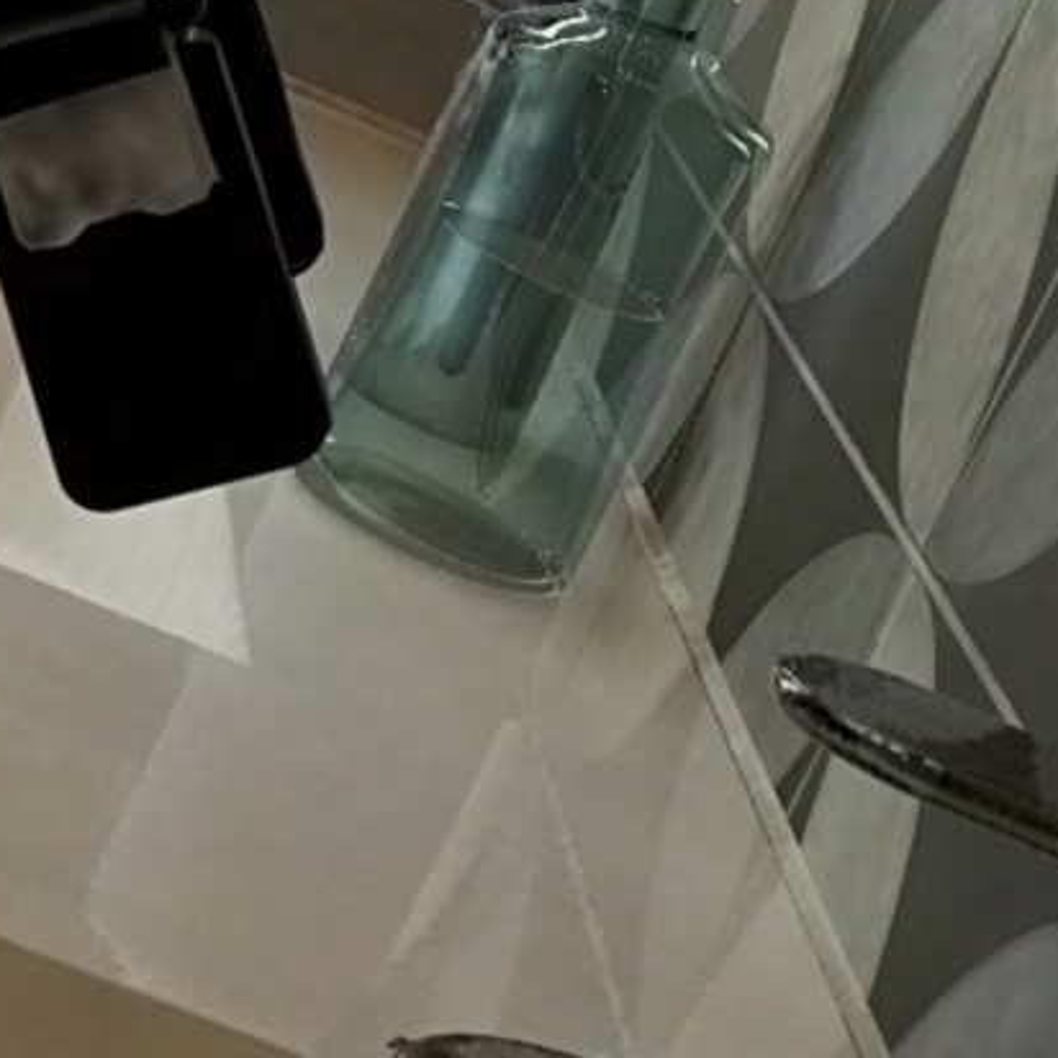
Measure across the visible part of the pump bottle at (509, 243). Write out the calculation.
Actual size ≈ 6.9 cm
Edge pixels: (410, 196), (690, 329)
Size in the image = √((690 − 410)² + (329 − 196)²) = 310 px
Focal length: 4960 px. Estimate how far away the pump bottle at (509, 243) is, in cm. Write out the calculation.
Distance from the camera = focal length × actual size ÷ size in the image = 4960 × 6.9 ÷ 310 = 110.4 cm
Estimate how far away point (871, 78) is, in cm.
120.3
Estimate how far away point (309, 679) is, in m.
0.980
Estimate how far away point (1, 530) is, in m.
1.349
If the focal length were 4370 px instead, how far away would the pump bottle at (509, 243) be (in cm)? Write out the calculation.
Distance from the camera = focal length × actual size ÷ size in the image = 4370 × 6.9 ÷ 310 = 97.3 cm
